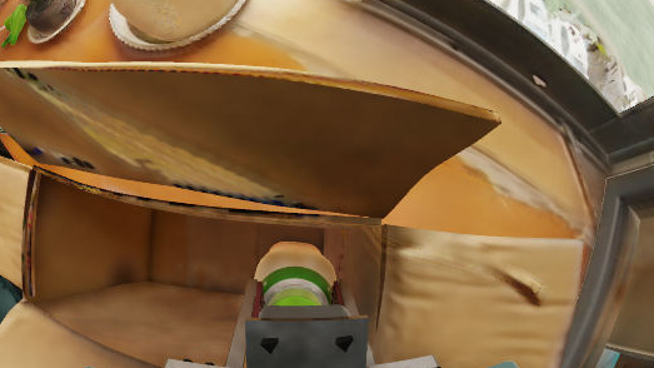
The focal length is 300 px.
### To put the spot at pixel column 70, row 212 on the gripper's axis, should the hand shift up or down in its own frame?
Up.

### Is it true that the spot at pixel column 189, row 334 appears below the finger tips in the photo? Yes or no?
Yes.

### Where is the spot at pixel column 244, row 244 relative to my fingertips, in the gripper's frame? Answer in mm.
Left 55mm, down 59mm, forward 158mm.

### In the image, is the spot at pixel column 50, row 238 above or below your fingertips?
Above.

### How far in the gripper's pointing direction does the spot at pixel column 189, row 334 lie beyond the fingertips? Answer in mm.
8mm.

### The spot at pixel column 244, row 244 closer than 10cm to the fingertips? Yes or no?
No.

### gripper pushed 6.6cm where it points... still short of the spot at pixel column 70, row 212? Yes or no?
No.

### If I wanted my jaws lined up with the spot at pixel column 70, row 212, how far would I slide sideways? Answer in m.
Left 0.172m.

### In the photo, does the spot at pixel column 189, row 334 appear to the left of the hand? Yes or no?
Yes.

